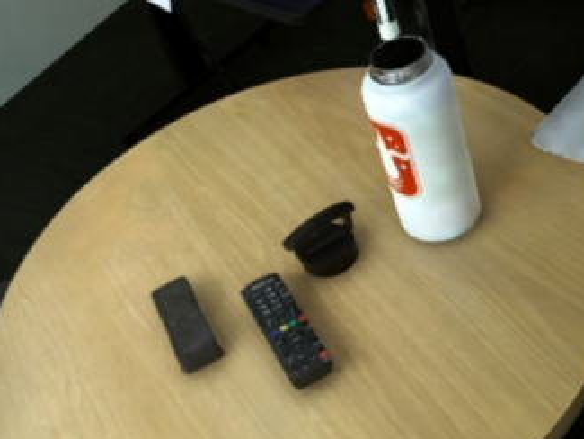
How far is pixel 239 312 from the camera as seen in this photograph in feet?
3.431

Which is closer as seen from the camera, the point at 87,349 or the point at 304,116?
the point at 87,349

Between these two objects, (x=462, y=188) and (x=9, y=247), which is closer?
(x=462, y=188)

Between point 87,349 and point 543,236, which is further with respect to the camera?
point 87,349

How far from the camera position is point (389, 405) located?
899 millimetres

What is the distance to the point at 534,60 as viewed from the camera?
2.283m

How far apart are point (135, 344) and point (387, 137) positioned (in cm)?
38.4

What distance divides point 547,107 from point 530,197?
1.175m

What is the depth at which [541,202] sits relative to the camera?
40.60 inches

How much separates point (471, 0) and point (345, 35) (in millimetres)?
355

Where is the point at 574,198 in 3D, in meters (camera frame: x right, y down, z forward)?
(0.306, -0.022, 1.021)

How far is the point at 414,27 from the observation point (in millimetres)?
1557

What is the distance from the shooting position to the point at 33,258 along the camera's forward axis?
123.3cm

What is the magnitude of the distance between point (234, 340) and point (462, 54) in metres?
0.822

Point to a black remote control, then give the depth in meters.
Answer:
[299,366], 0.933 meters

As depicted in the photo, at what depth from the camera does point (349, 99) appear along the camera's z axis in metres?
1.269

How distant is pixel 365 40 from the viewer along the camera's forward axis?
2.569m

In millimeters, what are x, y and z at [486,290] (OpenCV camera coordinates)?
(202, 75, 966)

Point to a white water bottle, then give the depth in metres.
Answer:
(423,128), 0.920 metres
